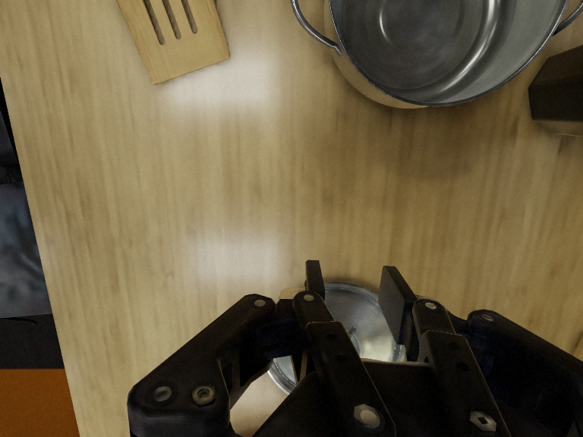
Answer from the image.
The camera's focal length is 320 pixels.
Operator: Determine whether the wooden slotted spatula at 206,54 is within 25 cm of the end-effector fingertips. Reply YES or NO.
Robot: YES
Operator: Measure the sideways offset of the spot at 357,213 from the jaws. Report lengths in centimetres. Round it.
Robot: right 2 cm
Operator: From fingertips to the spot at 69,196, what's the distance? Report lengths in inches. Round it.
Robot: 9 in
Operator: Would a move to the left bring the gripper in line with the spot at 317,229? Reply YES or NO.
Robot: YES
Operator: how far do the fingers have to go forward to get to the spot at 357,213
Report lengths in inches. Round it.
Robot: 3 in
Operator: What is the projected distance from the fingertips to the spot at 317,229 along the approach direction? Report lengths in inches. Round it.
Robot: 3 in
